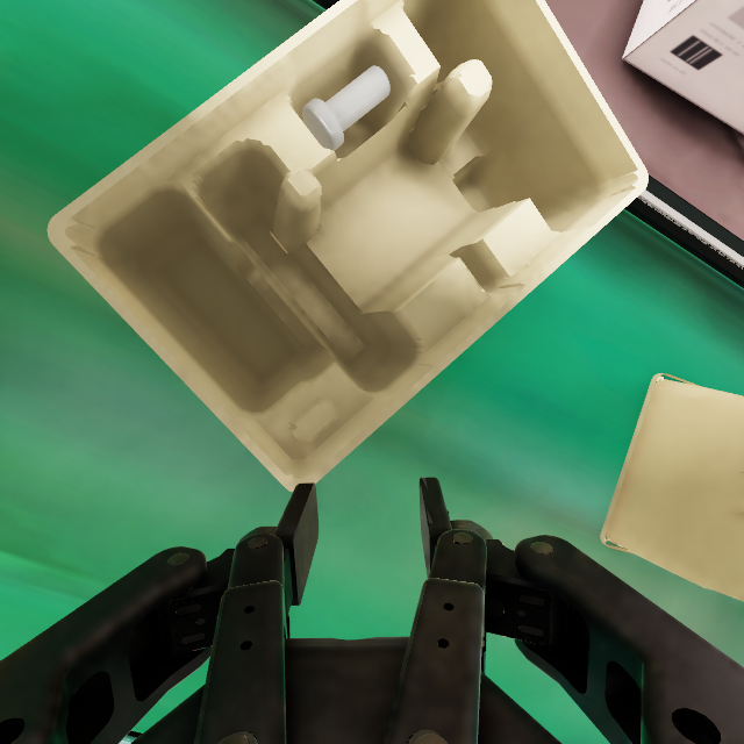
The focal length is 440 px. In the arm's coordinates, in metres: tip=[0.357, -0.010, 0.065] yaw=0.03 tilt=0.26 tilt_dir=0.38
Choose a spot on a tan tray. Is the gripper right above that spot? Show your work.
Tan tray: at (342, 251)
Spot straight below the gripper: (328, 427)
Error right in the picture ~ 0.011 m
Error up in the picture ~ 0.109 m
Picture right, in the arm's axes = (cos(yaw), sin(yaw)) = (cos(0.03), sin(0.03)) = (1.000, 0.030)
Picture up, in the arm's axes = (-sin(yaw), cos(yaw)) = (-0.030, 1.000)
Move = error right * picture right + error up * picture up = 0.011 * (1.000, 0.030) + 0.109 * (-0.030, 1.000) = (0.008, 0.109) m
New position = tip + move = (0.357, -0.010) + (0.008, 0.109) = (0.365, 0.099) m
Length of the move = sqrt(0.008**2 + 0.109**2) = 0.109 m
Lined up (within 0.02 m)? 0.109 >= 0.02, so no
